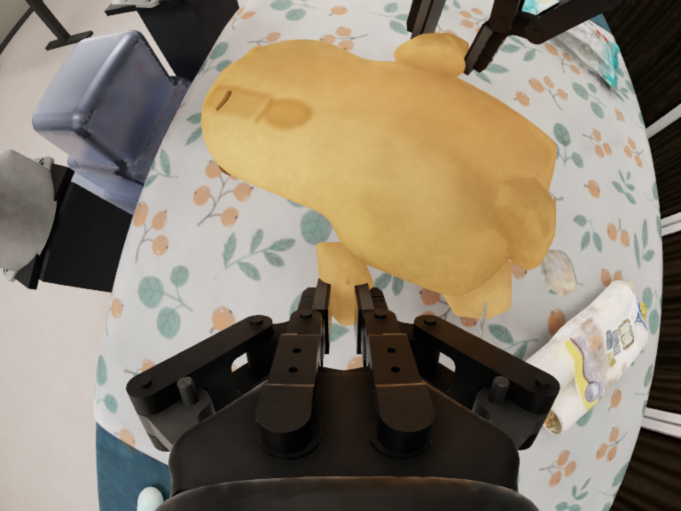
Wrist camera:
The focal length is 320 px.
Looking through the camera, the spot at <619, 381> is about 26.9 cm away.
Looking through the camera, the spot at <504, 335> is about 28.2 cm away.
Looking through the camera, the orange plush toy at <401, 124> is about 12.9 cm away.
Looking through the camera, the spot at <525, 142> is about 13.5 cm away.
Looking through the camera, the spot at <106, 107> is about 35.3 cm away.
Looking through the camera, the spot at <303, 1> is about 36.5 cm away.
